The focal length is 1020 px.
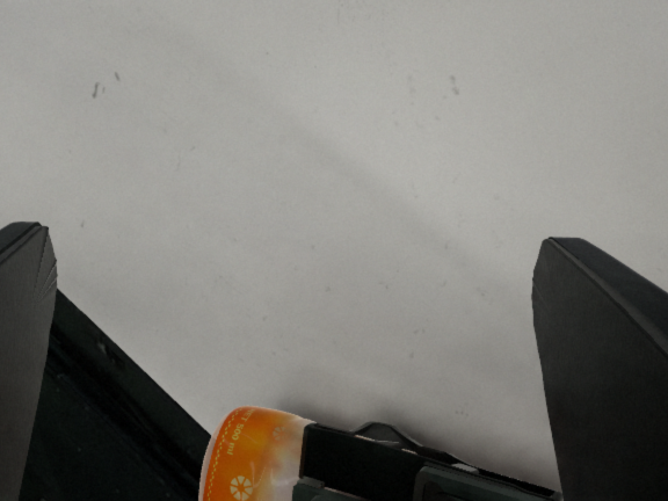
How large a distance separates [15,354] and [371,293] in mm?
348

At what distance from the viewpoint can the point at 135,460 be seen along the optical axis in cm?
54.8

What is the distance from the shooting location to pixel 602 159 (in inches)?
16.39

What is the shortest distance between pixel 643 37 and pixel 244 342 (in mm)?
238

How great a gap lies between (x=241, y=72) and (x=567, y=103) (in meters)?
0.160

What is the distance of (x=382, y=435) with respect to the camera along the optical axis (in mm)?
456

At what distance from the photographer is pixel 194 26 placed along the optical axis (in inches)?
19.81

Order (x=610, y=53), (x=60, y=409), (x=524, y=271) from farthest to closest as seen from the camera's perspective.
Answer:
(x=60, y=409) > (x=524, y=271) > (x=610, y=53)

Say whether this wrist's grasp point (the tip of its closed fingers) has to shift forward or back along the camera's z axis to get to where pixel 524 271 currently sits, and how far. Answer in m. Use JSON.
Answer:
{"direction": "forward", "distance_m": 0.294}

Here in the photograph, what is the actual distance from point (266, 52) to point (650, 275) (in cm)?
20.3

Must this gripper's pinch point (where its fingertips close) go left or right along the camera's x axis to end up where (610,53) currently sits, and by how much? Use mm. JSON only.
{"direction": "right", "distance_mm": 116}

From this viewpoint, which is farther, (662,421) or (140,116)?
(140,116)

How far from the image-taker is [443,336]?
460 millimetres

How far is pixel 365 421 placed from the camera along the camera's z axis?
0.485 meters

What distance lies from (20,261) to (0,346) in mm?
13

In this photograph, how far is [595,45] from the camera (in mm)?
412

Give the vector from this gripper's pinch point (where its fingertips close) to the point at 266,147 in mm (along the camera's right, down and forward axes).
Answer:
(-27, -46, 348)

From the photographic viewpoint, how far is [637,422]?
10.6cm

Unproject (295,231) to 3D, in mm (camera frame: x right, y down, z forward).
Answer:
(-19, -9, 490)

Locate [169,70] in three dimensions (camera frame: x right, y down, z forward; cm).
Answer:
(-8.3, -9.1, 51.4)

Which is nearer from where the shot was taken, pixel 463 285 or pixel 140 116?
pixel 463 285

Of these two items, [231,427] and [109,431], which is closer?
[231,427]

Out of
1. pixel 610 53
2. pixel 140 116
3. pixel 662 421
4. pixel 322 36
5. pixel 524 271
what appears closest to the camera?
pixel 662 421

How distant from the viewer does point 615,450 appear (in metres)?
0.115

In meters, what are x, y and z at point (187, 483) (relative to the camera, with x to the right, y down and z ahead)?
(-0.079, 0.125, 0.548)

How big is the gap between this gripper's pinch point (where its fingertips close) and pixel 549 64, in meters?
0.302

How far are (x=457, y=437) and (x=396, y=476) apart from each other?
82mm
